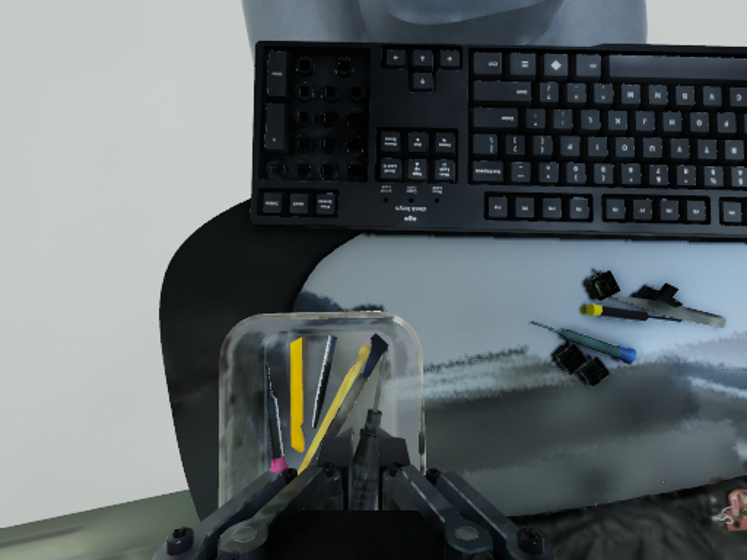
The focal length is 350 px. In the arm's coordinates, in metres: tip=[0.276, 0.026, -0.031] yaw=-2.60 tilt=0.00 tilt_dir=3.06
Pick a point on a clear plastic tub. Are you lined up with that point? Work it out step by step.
Clear plastic tub: pixel (247, 420)
Where the gripper would land: (367, 404)
Error right in the image: about -0.077 m
Error up in the image: about -0.005 m
Image right, in the arm's axes = (cos(yaw), sin(yaw)) = (cos(-2.60), sin(-2.60)) = (-0.857, -0.516)
Image up, in the arm's axes = (-sin(yaw), cos(yaw)) = (0.516, -0.857)
Move = error right * image right + error up * image up = -0.077 * (-0.857, -0.516) + (-0.005) * (0.516, -0.857) = (0.063, 0.044) m
New position = tip + move = (0.276, 0.026) + (0.063, 0.044) = (0.339, 0.070) m
Length of the move = sqrt(0.063^2 + 0.044^2) = 0.077 m
Lined up (within 0.02 m)? 0.077 >= 0.02, so no
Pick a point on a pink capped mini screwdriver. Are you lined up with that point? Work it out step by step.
Pink capped mini screwdriver: pixel (276, 444)
Where the gripper would land: (367, 404)
Error right in the image: about -0.059 m
Error up in the image: about -0.023 m
Image right, in the arm's axes = (cos(yaw), sin(yaw)) = (cos(-2.60), sin(-2.60)) = (-0.857, -0.516)
Image up, in the arm's axes = (-sin(yaw), cos(yaw)) = (0.516, -0.857)
Move = error right * image right + error up * image up = -0.059 * (-0.857, -0.516) + (-0.023) * (0.516, -0.857) = (0.039, 0.050) m
New position = tip + move = (0.276, 0.026) + (0.039, 0.050) = (0.315, 0.076) m
Length of the move = sqrt(0.039^2 + 0.050^2) = 0.063 m
Lined up (within 0.02 m)? 0.063 >= 0.02, so no
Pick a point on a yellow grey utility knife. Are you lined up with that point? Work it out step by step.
Yellow grey utility knife: pixel (327, 429)
Where the gripper would land: (367, 404)
Error right in the image: about -0.027 m
Error up in the image: about -0.016 m
Image right, in the arm's axes = (cos(yaw), sin(yaw)) = (cos(-2.60), sin(-2.60)) = (-0.857, -0.516)
Image up, in the arm's axes = (-sin(yaw), cos(yaw)) = (0.516, -0.857)
Move = error right * image right + error up * image up = -0.027 * (-0.857, -0.516) + (-0.016) * (0.516, -0.857) = (0.015, 0.028) m
New position = tip + move = (0.276, 0.026) + (0.015, 0.028) = (0.291, 0.054) m
Length of the move = sqrt(0.015^2 + 0.028^2) = 0.032 m
Lined up (within 0.02 m)? 0.032 >= 0.02, so no
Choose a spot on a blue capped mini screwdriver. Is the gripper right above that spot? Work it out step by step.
Blue capped mini screwdriver: pixel (607, 347)
Where the gripper would land: (367, 404)
Error right in the image: about 0.167 m
Error up in the image: about 0.039 m
Image right, in the arm's axes = (cos(yaw), sin(yaw)) = (cos(-2.60), sin(-2.60)) = (-0.857, -0.516)
Image up, in the arm's axes = (-sin(yaw), cos(yaw)) = (0.516, -0.857)
Move = error right * image right + error up * image up = 0.167 * (-0.857, -0.516) + 0.039 * (0.516, -0.857) = (-0.123, -0.120) m
New position = tip + move = (0.276, 0.026) + (-0.123, -0.120) = (0.153, -0.094) m
Length of the move = sqrt((-0.123)^2 + (-0.120)^2) = 0.172 m
Lined up (within 0.02 m)? 0.172 >= 0.02, so no
